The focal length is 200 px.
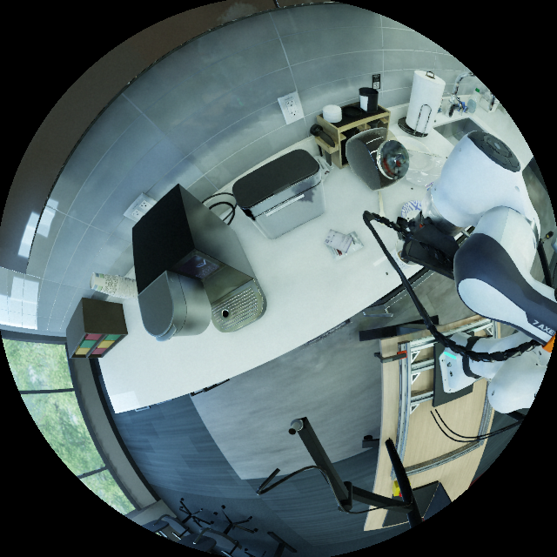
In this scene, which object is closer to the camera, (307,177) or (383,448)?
(307,177)

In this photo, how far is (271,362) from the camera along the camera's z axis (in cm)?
142.7

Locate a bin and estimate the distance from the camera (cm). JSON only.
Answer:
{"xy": [283, 181], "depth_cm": 45.4}

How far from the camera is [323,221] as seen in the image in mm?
632

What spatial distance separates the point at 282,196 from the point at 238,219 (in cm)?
30.7

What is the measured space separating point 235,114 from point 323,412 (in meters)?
1.78

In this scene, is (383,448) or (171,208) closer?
(171,208)

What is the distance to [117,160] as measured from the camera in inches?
13.49

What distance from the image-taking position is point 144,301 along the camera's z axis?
360 mm

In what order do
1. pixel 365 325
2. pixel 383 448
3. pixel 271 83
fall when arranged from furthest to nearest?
1. pixel 365 325
2. pixel 383 448
3. pixel 271 83

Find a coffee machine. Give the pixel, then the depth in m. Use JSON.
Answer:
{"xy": [210, 262], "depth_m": 0.417}

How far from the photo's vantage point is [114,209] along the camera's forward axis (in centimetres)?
46.2

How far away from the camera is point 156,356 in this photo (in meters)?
0.73

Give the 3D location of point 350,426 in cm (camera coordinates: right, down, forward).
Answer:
(56.0, 115.7, 114.2)

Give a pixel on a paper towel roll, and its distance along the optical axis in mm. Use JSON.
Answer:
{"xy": [414, 114], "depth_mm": 477}

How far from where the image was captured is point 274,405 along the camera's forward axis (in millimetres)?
1345

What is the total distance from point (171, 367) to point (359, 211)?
96.3cm

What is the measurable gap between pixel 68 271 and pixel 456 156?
1165 millimetres

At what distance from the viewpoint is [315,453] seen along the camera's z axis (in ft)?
0.74

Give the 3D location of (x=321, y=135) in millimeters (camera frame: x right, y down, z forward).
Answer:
(147, -487, 529)
